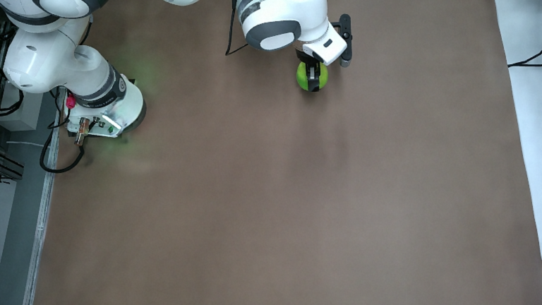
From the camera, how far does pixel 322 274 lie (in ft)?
3.694

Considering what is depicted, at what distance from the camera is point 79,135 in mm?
1250

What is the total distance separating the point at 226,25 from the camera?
1.403 metres

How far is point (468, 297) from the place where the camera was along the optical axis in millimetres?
1064

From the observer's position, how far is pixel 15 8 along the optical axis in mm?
808

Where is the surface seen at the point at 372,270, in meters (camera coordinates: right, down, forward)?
(0.234, 0.269, 1.113)

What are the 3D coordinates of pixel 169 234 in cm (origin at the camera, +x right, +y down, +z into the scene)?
(-25.3, 20.5, 121.4)

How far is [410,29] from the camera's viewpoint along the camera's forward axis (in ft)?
4.300

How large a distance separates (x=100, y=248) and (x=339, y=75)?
30.01 inches

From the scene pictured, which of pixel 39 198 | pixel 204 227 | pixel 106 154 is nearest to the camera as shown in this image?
pixel 204 227

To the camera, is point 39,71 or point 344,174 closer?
point 39,71

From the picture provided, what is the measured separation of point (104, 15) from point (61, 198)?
22.58 inches

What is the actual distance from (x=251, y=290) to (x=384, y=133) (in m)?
0.505

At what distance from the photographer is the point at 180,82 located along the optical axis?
1.360 metres

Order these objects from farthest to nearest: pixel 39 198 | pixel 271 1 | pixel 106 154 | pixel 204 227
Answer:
pixel 39 198 > pixel 106 154 > pixel 204 227 > pixel 271 1

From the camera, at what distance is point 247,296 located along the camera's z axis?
1.135 metres

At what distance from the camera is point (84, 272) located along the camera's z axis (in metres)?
1.213

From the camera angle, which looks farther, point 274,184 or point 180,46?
point 180,46

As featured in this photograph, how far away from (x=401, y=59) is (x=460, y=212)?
424 millimetres

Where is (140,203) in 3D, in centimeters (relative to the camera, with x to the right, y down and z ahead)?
(-33.6, 13.2, 125.4)

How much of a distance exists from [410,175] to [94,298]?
82.4cm

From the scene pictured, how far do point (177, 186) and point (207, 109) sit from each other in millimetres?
227

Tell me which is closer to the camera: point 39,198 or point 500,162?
point 500,162
